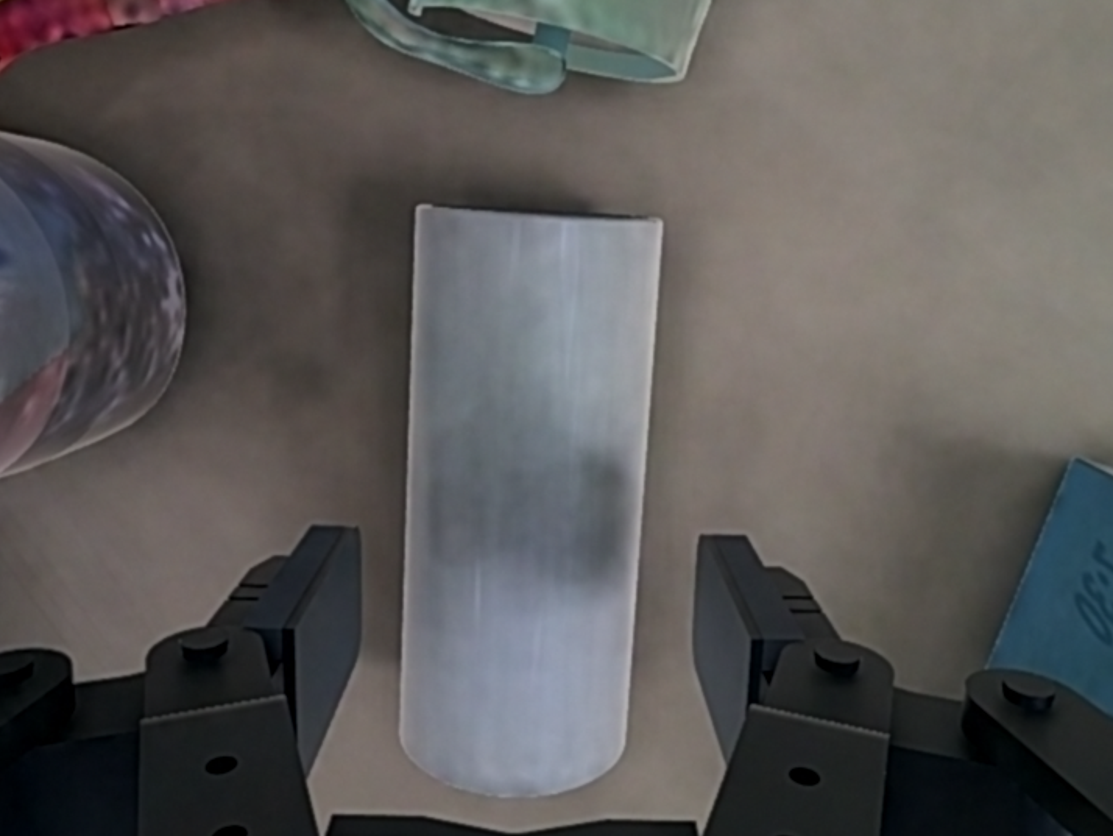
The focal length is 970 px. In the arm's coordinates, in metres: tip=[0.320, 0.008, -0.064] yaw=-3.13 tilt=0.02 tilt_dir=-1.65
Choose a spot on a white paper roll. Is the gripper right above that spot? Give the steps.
White paper roll: at (504, 356)
Spot straight below the gripper: (529, 565)
Error right in the picture ~ -0.005 m
Error up in the picture ~ 0.035 m
Picture right, in the arm's axes = (cos(yaw), sin(yaw)) = (cos(-3.13), sin(-3.13)) = (-1.000, -0.012)
Picture up, in the arm's axes = (-sin(yaw), cos(yaw)) = (0.012, -1.000)
Move = error right * picture right + error up * picture up = -0.005 * (-1.000, -0.012) + 0.035 * (0.012, -1.000) = (0.005, -0.035) m
Target = tip + move = (0.320, 0.008) + (0.005, -0.035) = (0.325, -0.027) m
Distance to move = sqrt(0.005**2 + (-0.035)**2) = 0.035 m
Lined up (within 0.02 m)? 0.035 >= 0.02, so no
